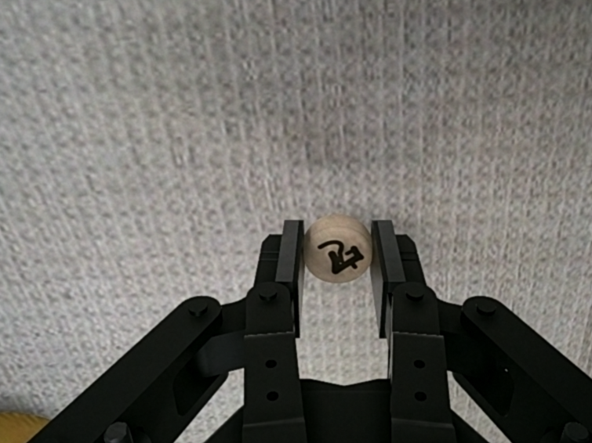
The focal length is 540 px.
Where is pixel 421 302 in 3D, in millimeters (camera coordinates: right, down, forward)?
(34, 22, 146)

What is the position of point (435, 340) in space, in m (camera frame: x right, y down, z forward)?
(0.033, 0.028, 0.127)

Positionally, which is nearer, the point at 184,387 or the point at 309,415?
the point at 309,415

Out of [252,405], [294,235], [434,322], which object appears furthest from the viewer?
[294,235]

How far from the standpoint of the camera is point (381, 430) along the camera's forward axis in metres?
0.11

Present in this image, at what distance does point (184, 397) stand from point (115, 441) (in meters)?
0.03

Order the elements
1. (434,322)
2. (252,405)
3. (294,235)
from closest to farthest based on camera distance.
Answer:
(252,405)
(434,322)
(294,235)

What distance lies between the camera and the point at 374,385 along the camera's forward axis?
0.12 meters

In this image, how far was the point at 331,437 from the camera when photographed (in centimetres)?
11.3

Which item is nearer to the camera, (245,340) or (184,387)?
(245,340)

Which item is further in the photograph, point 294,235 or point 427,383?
point 294,235

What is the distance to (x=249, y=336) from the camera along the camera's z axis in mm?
131

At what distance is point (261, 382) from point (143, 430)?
0.104 feet

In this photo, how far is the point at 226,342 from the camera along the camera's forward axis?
14.7 centimetres

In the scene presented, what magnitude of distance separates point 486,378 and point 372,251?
5.7 centimetres

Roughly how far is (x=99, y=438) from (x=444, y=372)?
0.241 feet

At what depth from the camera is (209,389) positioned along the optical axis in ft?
0.49

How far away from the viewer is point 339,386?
12.5cm

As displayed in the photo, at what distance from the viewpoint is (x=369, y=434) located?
11.3 cm

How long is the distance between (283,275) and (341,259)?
0.110ft

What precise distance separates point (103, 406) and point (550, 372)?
10.0 cm

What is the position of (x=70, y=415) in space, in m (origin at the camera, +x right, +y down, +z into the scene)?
(-0.047, 0.041, 0.119)

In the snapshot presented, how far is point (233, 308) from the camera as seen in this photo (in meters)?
0.15
